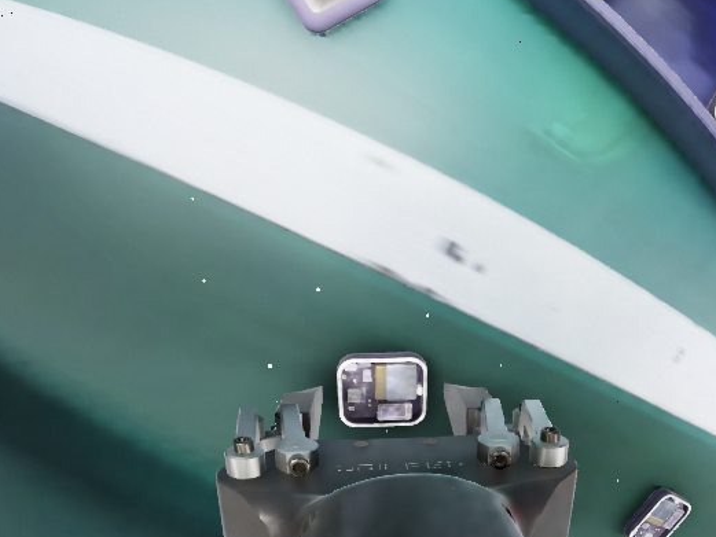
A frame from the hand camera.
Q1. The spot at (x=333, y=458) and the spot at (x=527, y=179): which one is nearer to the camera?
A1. the spot at (x=333, y=458)

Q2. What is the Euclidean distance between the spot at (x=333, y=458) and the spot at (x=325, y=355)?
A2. 125 mm

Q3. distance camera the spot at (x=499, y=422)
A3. 129 mm

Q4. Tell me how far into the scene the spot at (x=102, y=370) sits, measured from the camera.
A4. 251 mm

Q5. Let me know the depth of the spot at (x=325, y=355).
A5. 248 mm

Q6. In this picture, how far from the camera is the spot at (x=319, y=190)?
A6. 225 mm

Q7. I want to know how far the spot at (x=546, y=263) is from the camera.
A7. 231 mm

